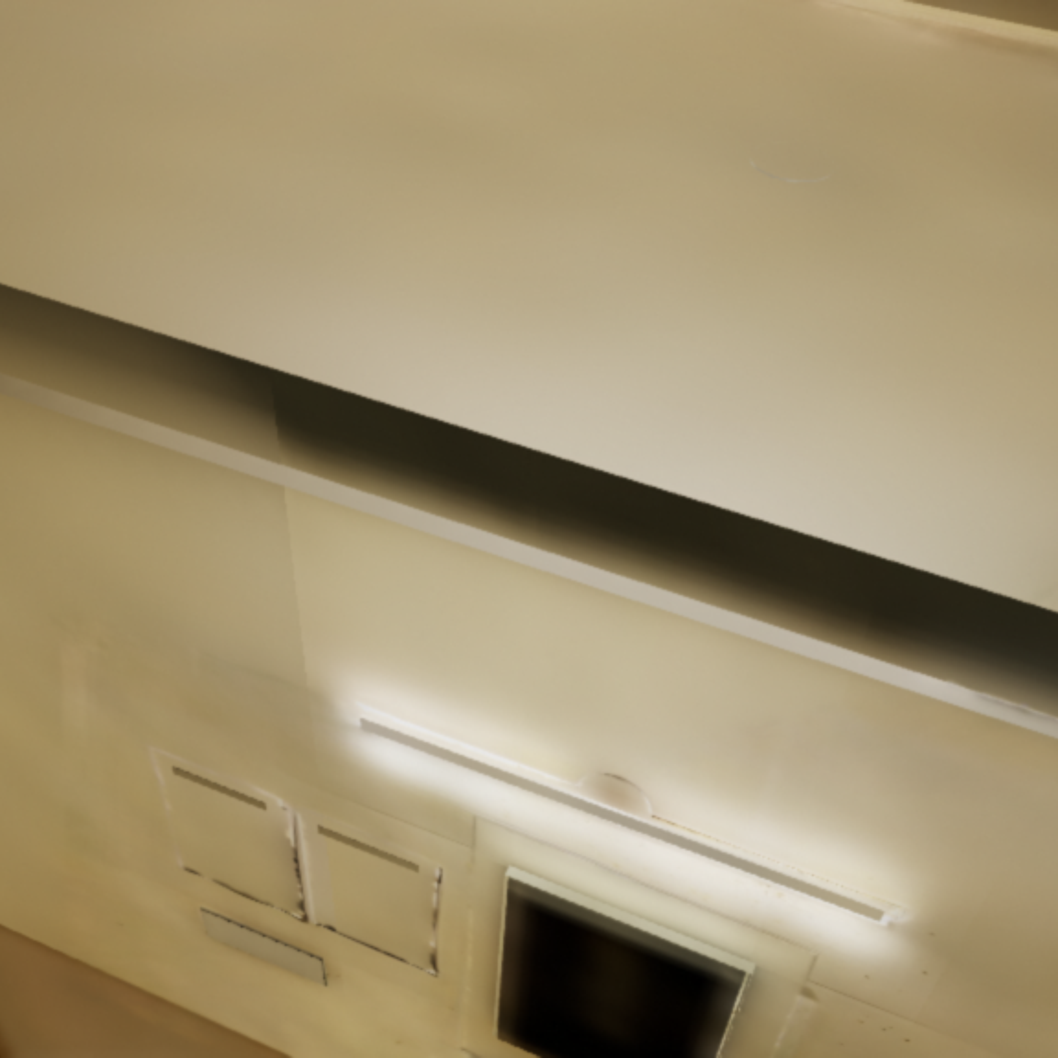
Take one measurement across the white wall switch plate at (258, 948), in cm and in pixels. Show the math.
Actual size ≈ 21.6 cm
Edge pixels: (204, 920), (326, 973)
Apparent size = √((326 − 204)² + (973 − 920)²) = 133 px
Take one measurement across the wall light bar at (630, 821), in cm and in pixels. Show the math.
Actual size ≈ 60.1 cm
Edge pixels: (360, 720), (883, 916)
Apparent size = √((883 − 360)² + (916 − 720)²) = 559 px
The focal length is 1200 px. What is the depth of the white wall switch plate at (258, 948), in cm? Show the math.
Depth = focal length × actual size / apparent size = 1200 × 21.6 / 133 = 194.9 cm
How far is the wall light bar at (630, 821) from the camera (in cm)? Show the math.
Depth = focal length × actual size / apparent size = 1200 × 60.1 / 559 = 129.0 cm
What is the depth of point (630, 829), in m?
1.294
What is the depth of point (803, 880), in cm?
124.0
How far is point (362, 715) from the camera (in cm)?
135.4
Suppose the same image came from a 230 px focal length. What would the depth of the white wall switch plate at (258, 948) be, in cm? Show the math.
Depth = focal length × actual size / apparent size = 230 × 21.6 / 133 = 37.4 cm
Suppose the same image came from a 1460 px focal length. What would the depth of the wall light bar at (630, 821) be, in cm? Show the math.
Depth = focal length × actual size / apparent size = 1460 × 60.1 / 559 = 157.0 cm
